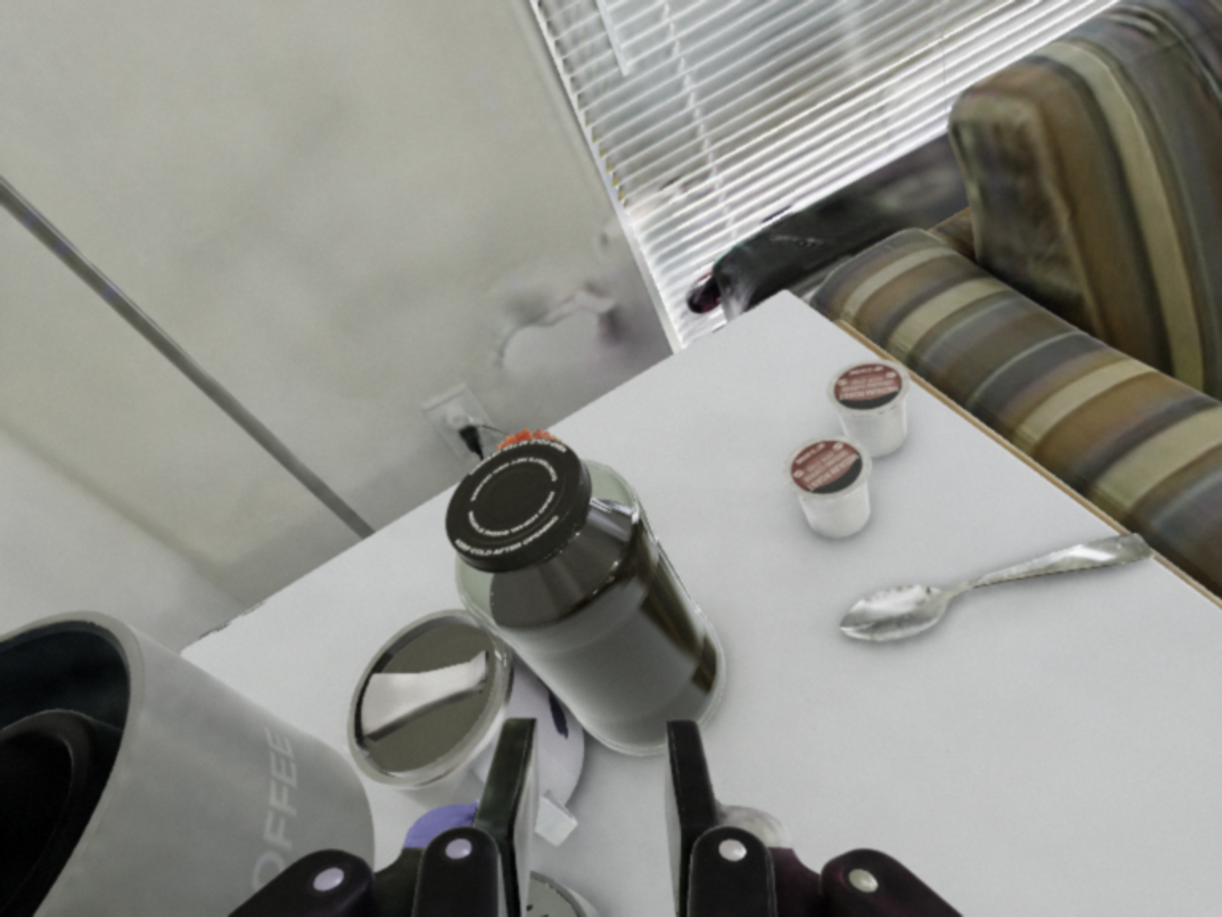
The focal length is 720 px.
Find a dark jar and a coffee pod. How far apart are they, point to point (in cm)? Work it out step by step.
Dark jar: pixel (568, 620), depth ≈ 28.9 cm
Coffee pod: pixel (871, 422), depth ≈ 43.8 cm
Offset in the image plane ≈ 19.6 cm
Depth offset = 43.8 - 28.9 = 14.9 cm
Distance = sqrt(offset in the image plane^2 + depth offset^2) = sqrt(19.6^2 + 14.9^2) = 24.6 cm
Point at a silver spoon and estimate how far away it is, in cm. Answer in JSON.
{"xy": [882, 612], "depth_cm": 39.2}
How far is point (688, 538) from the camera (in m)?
0.477
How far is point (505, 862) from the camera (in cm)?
12.1
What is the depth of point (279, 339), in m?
0.874
